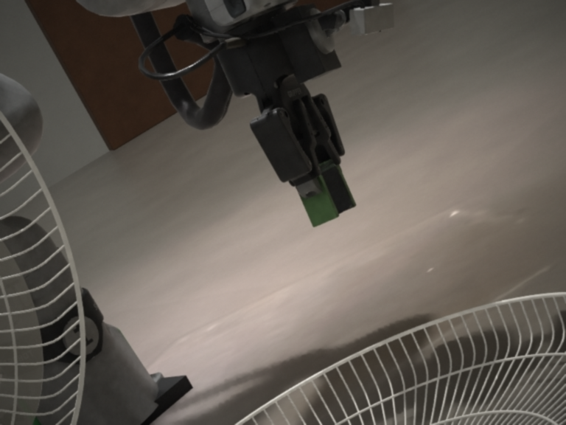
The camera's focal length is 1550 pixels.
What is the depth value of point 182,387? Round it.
roughly 1.7 m
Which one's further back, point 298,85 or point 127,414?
point 127,414
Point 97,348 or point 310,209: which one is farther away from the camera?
point 97,348
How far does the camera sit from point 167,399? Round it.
roughly 1.6 m
